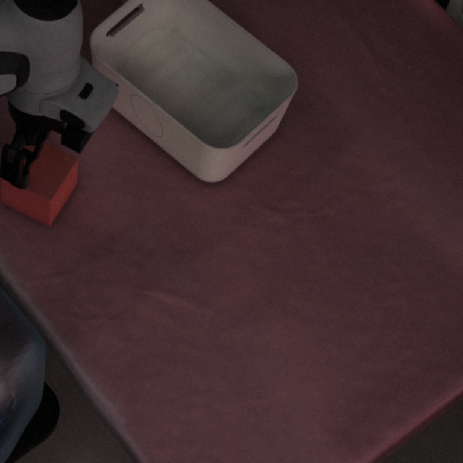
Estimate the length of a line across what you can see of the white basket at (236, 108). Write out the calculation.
Actual size ≈ 25.8 cm
Edges: (112, 12), (266, 139)
Size in pixels = √((266 − 112)² + (139 − 12)²) = 200 px
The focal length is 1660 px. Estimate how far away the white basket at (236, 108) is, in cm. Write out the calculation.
Depth = focal length × actual size ÷ size in pixels = 1660 × 25.8 ÷ 200 = 214.1 cm
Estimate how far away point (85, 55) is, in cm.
223.2
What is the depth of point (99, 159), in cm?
215.6
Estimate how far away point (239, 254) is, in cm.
210.7
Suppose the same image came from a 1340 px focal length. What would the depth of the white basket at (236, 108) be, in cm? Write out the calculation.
Depth = focal length × actual size ÷ size in pixels = 1340 × 25.8 ÷ 200 = 172.9 cm
